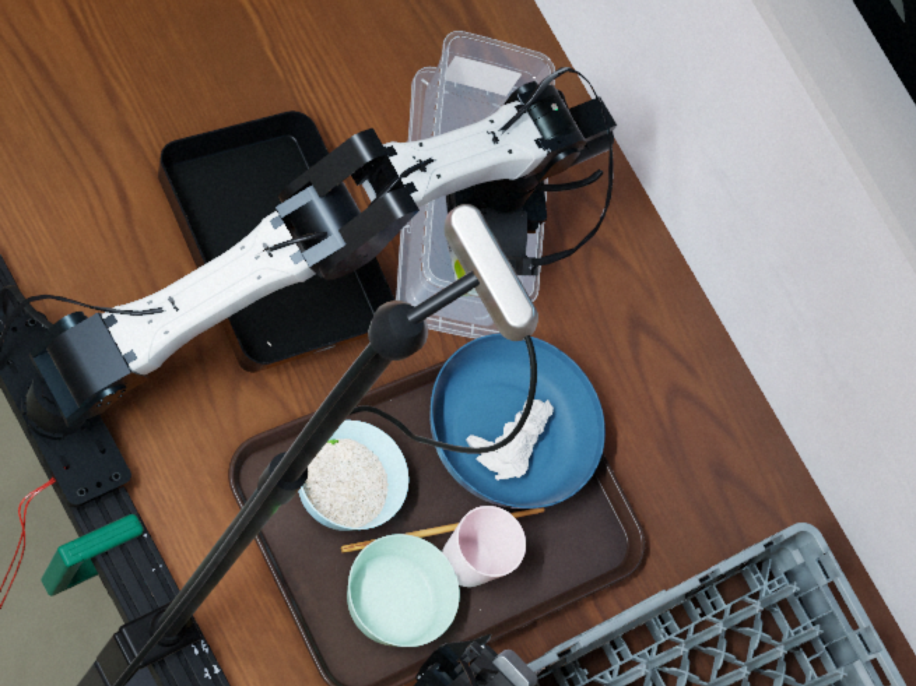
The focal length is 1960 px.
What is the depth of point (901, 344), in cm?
208.2
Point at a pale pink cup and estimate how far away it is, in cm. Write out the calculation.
Pixel: (474, 559)
Endpoints: (450, 562), (520, 526)
Apparent size = sqrt((520 - 450)**2 + (562 - 526)**2) = 79 px
Physical size ~ 8.2 cm
Depth = focal length * physical size / apparent size = 1960 * 8.2 / 79 = 203.4 cm
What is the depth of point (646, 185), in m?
2.351
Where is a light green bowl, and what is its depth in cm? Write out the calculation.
Pixel: (409, 598)
Endpoints: (402, 535), (402, 646)
Apparent size = 646 - 535 = 111 px
Physical size ~ 11.6 cm
Depth = focal length * physical size / apparent size = 1960 * 11.6 / 111 = 204.8 cm
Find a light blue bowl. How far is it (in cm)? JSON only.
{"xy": [383, 447], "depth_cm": 207.9}
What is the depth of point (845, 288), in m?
2.122
